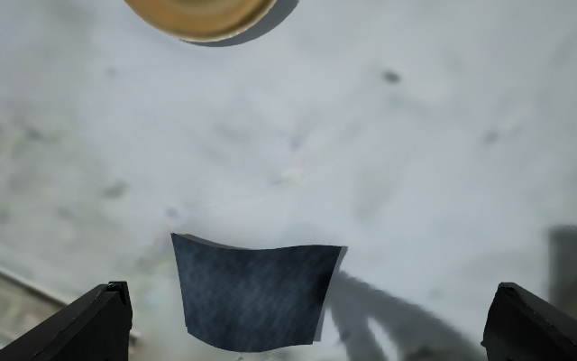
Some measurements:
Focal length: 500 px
Align with the spot at x=187, y=298: left or right?
1. left 2. right
Answer: 1
Please check if the fingers are aligned to the spot at x=181, y=255 within 2.5 cm.
1. Yes 2. No
Answer: 2
If the hand keeps moving straight where it points, how far until the fingertips are level with the spot at x=181, y=255?
1. 6.1 cm 2. 4.2 cm
Answer: 1
What advance is still needed to bring the fingertips level with the spot at x=292, y=258?
1. 13.0 cm 2. 8.4 cm 3. 5.4 cm 4. 20.0 cm
Answer: 3
How deep is the spot at x=187, y=298 relative to the fingertips, in the gripper's pointing direction?
1. 8.9 cm 2. 13.7 cm 3. 3.7 cm 4. 5.7 cm
Answer: 4
